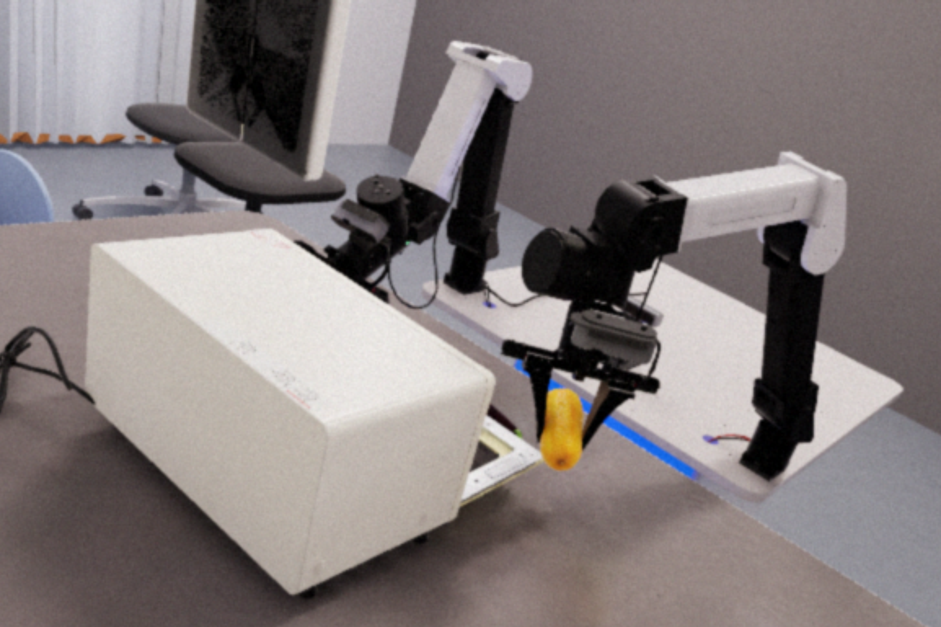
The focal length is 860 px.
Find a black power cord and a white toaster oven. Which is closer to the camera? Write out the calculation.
Black power cord: pixel (17, 350), depth ≈ 93.7 cm
White toaster oven: pixel (175, 360), depth ≈ 78.5 cm
Depths: 78.5 < 93.7
Closer: white toaster oven
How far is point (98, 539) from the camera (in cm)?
78.3
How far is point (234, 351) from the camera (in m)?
0.728
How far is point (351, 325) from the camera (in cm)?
83.0
